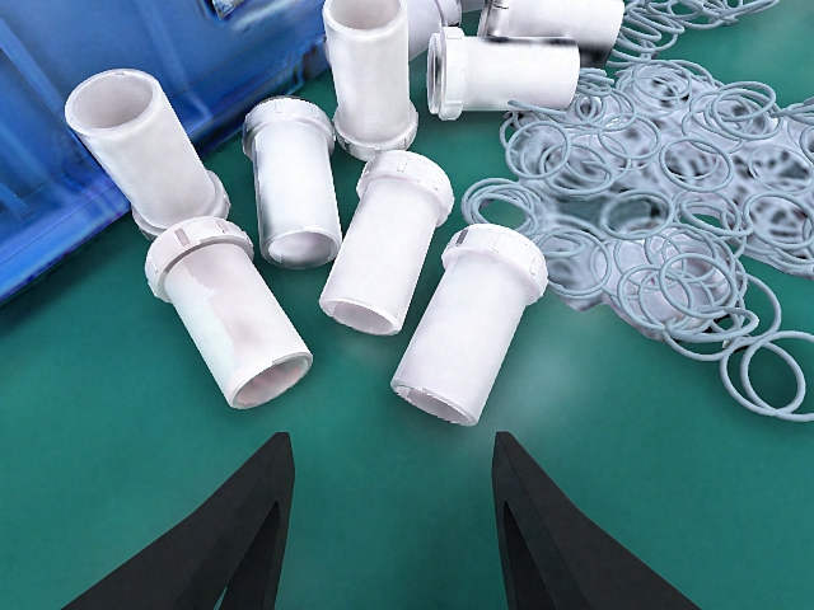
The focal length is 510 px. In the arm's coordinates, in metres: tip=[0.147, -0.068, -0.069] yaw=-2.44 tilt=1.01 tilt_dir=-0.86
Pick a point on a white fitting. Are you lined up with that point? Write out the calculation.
White fitting: at (455, 370)
Spot straight below the gripper: (396, 466)
Offset right in the picture ≈ 0.015 m
Offset up in the picture ≈ 0.018 m
Picture right, in the arm's axes = (cos(yaw), sin(yaw)) = (cos(-2.44), sin(-2.44)) = (-0.764, -0.645)
Picture up, in the arm's axes = (-sin(yaw), cos(yaw)) = (0.645, -0.764)
Move = offset right × picture right + offset up × picture up = 0.015 × (-0.764, -0.645) + 0.018 × (0.645, -0.764) = (0.000, -0.023) m
New position = tip + move = (0.147, -0.068) + (0.000, -0.023) = (0.147, -0.091) m
Distance to move = √(0.000² + (-0.023)²) = 0.023 m
Lined up (within 0.02 m)? 0.023 ≥ 0.02, so no
